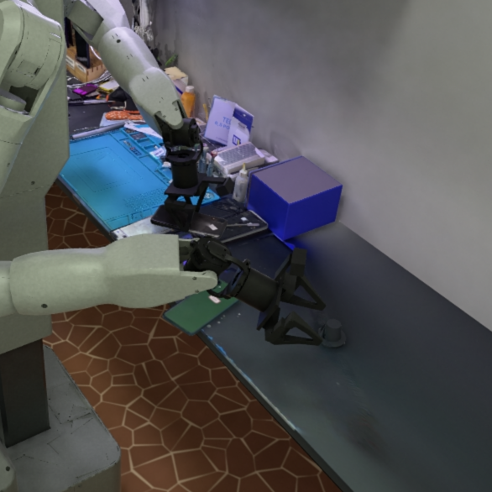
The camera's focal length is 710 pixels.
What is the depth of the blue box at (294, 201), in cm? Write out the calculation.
Real size: about 18.9 cm
Opposite edges: (282, 161), (304, 232)
Size in pixels = sqrt((304 - 282)^2 + (232 - 161)^2) = 74 px
Distance = focal length * real size / size in pixels = 710 * 18.9 / 74 = 181.3 cm
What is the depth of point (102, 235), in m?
3.00
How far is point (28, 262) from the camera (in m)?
1.15
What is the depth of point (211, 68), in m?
2.03
